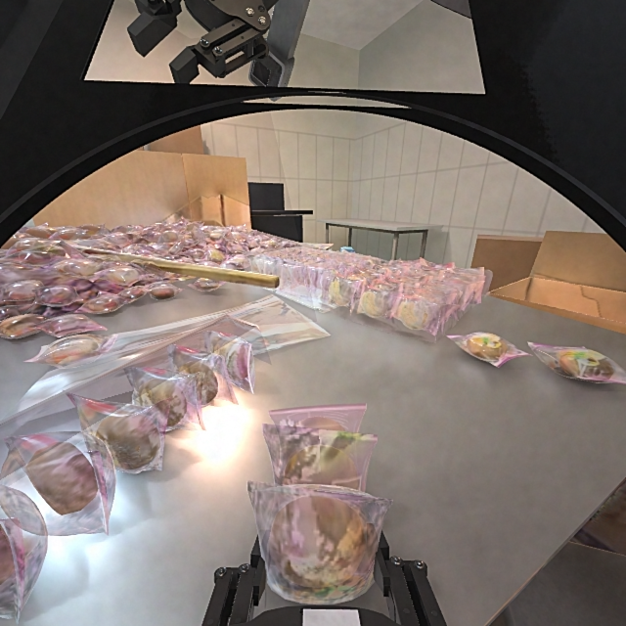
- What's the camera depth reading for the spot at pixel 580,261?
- 0.858 m
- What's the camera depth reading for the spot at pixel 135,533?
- 0.192 m
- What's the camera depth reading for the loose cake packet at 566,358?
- 0.363 m
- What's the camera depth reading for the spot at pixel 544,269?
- 0.927 m
